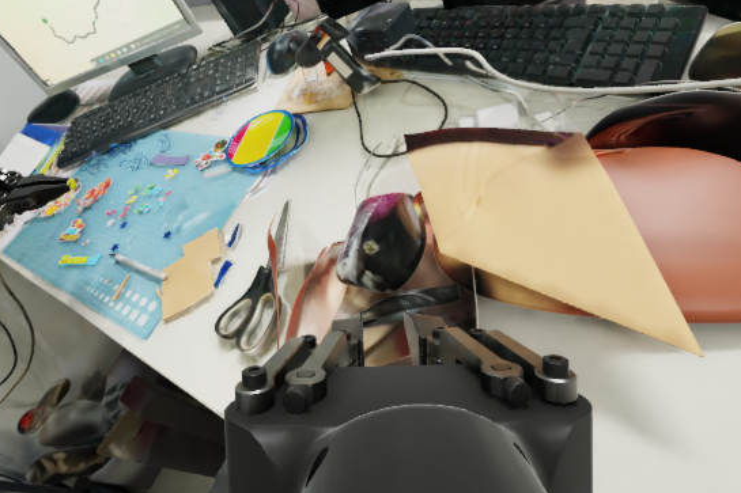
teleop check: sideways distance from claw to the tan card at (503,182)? 10 centimetres right
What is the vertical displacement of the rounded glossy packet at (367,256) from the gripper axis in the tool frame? 1 centimetre up
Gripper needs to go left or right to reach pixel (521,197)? Right
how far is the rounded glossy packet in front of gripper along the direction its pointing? 15 centimetres
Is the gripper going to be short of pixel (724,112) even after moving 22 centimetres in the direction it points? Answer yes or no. No
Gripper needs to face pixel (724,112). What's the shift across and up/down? 27 centimetres right; 13 centimetres up
